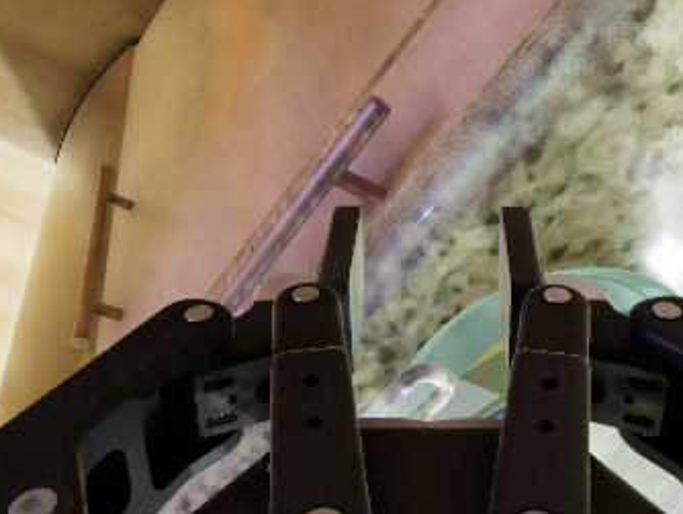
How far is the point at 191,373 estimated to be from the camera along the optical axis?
0.475 feet

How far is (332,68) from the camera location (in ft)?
1.45

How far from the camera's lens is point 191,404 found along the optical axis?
0.15m

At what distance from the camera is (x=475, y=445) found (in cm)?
11.6

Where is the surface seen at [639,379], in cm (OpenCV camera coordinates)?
(5.2, 2.1, 13.7)

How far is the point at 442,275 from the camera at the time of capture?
0.26m

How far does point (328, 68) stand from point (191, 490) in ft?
0.77

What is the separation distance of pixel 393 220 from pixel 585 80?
0.08 metres

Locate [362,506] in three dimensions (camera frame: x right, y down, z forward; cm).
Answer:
(0.3, 2.9, 10.0)

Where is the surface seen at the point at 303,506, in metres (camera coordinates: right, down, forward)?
(-0.004, 0.029, 0.101)

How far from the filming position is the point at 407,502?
108 millimetres

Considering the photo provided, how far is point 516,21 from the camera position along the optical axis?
306mm

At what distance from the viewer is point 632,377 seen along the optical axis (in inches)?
5.42

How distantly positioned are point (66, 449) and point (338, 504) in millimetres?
42

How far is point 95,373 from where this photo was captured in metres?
0.13
